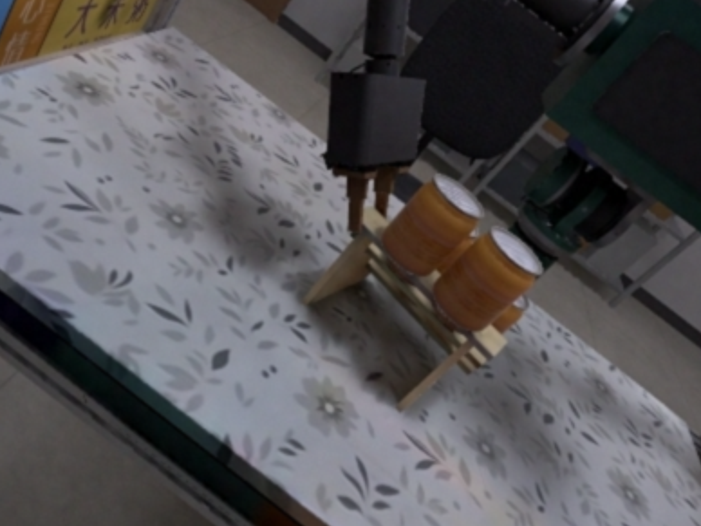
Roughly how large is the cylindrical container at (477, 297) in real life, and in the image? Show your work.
Physical span ≈ 10.5 cm
Opposite edges: (449, 317), (523, 243)
Span in pixels = √((523 - 449)² + (317 - 243)²) = 105 px
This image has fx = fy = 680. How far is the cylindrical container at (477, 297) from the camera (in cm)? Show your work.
Distance = focal length · physical span / span in pixels = 680 · 10.5 / 105 = 68.0 cm
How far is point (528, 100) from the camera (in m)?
2.00
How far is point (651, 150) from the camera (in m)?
1.04
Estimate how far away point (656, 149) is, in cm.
103.8
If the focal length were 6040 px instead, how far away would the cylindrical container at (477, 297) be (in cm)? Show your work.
Distance = focal length · physical span / span in pixels = 6040 · 10.5 / 105 = 604.0 cm
